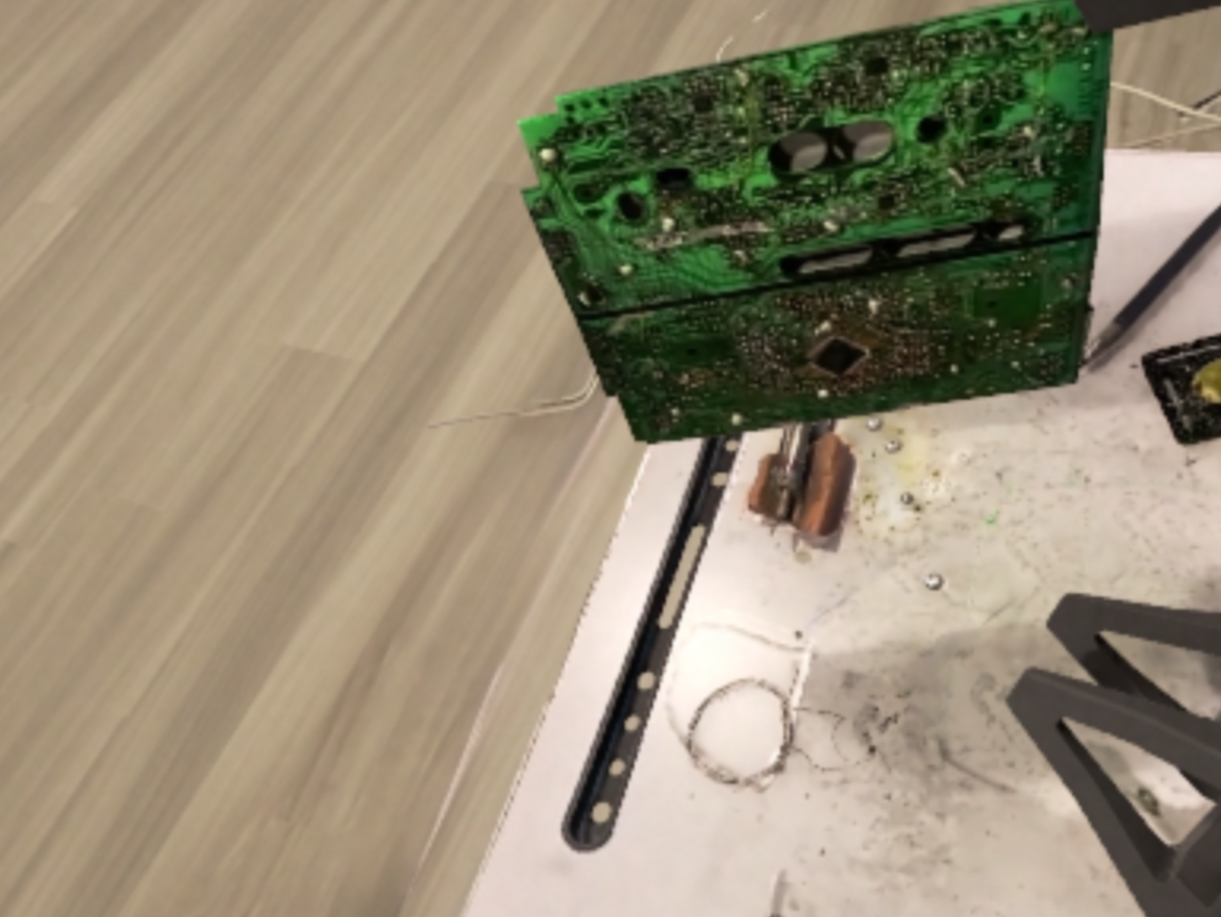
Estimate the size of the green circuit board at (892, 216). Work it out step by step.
True size ≈ 17.7 cm
Edges: (555, 273), (1103, 182)
Size in pixels = √((1103 - 555)² + (273 - 182)²) = 556 px
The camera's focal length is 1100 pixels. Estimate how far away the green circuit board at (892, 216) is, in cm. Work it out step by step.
Depth = focal length × true size / size in pixels = 1100 × 17.7 / 556 = 35.0 cm
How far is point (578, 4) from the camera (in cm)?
129.6
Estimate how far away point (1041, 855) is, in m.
0.44
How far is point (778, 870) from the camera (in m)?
0.46
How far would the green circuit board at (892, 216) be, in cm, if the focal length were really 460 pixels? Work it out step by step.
Depth = focal length × true size / size in pixels = 460 × 17.7 / 556 = 14.6 cm
